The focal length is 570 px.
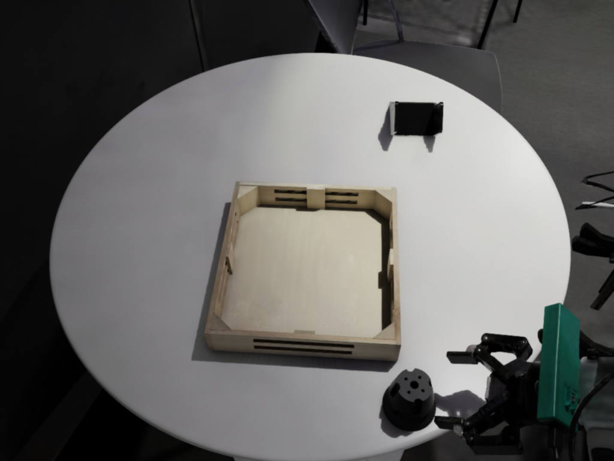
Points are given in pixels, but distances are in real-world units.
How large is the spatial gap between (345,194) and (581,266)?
1.585 m

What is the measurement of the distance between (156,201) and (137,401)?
0.380 m

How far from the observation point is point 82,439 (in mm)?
1845

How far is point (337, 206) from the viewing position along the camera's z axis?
1.017 metres

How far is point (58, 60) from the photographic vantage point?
1.375 meters

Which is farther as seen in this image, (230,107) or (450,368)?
(230,107)

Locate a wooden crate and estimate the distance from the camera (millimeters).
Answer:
[279,254], 958 millimeters

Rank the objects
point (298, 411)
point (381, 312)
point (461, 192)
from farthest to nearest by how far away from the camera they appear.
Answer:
point (461, 192), point (381, 312), point (298, 411)

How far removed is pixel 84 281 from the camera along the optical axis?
0.937 meters

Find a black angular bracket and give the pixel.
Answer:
(430,116)

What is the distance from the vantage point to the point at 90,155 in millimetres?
1121

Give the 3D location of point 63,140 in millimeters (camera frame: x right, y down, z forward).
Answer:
(-636, -234, 1483)

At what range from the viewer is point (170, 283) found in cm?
93.1

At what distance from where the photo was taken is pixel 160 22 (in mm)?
1650

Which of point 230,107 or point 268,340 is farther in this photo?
point 230,107

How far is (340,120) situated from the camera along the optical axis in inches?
45.87

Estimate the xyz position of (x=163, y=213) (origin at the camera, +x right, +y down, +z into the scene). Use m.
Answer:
(-0.258, -0.031, 1.024)

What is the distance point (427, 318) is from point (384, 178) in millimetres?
300

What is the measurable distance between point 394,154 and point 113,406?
1.370m
